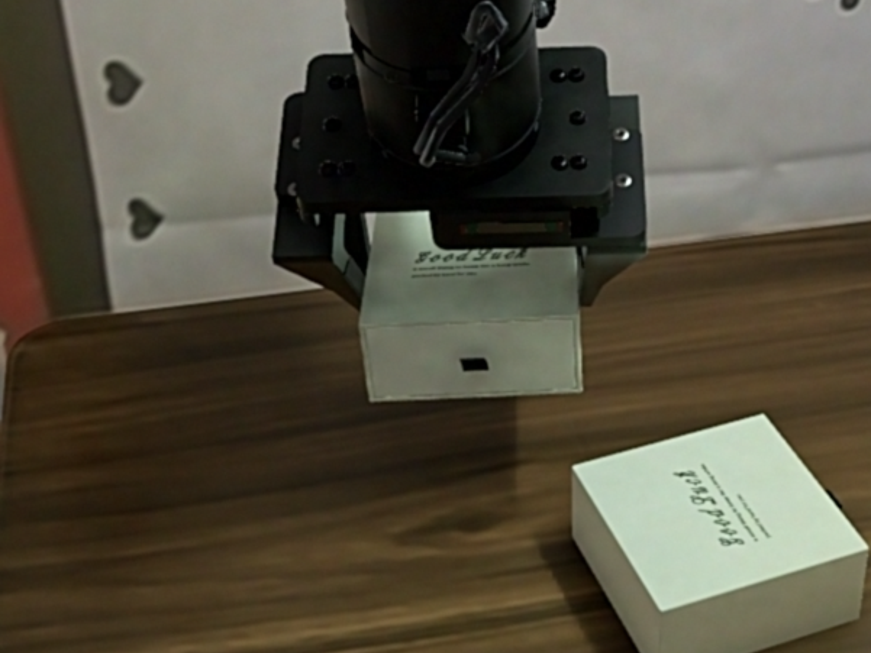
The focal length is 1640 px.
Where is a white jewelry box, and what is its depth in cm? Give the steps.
Location: (696, 585)
Edge pixels: (598, 579), (840, 502)
Size in pixels = sqrt((840 - 598)**2 + (579 - 502)**2) = 254 px
Physical size ~ 8.9 cm
Distance from the camera = focal length * physical size / size in pixels = 1640 * 8.9 / 254 = 57.5 cm
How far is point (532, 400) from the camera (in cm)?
67.7
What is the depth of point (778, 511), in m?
0.570
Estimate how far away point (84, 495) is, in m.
0.633
